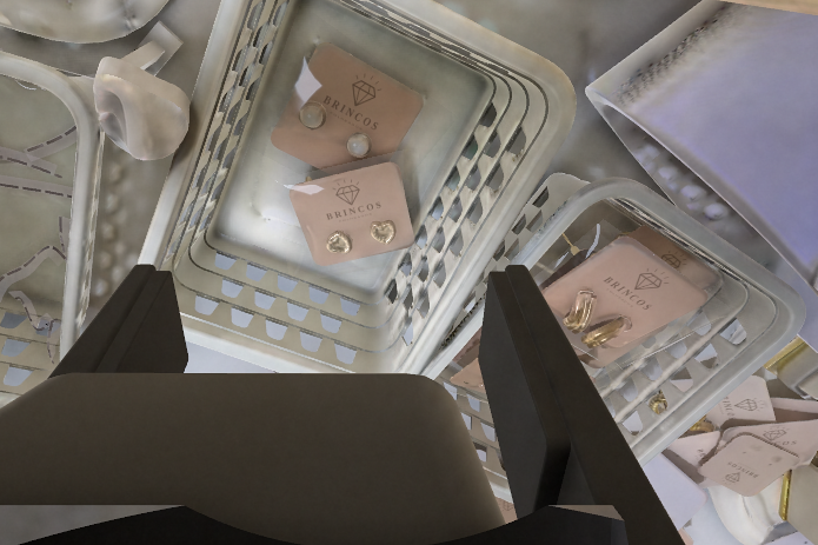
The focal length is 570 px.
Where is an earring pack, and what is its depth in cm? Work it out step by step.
Location: (323, 228)
Opposite edges: (281, 228), (425, 201)
Apparent span = sqrt((425 - 281)^2 + (228 - 201)^2) = 147 px
Physical span: about 6.5 cm
Depth = focal length * physical span / apparent span = 570 * 6.5 / 147 = 25.2 cm
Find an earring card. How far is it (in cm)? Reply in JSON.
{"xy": [325, 75], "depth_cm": 23.7}
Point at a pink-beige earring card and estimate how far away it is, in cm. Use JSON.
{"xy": [757, 472], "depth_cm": 33.4}
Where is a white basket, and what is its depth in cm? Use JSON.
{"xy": [11, 97], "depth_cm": 24.7}
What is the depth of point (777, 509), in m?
0.375
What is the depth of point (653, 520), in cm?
6.3
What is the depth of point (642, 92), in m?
0.192
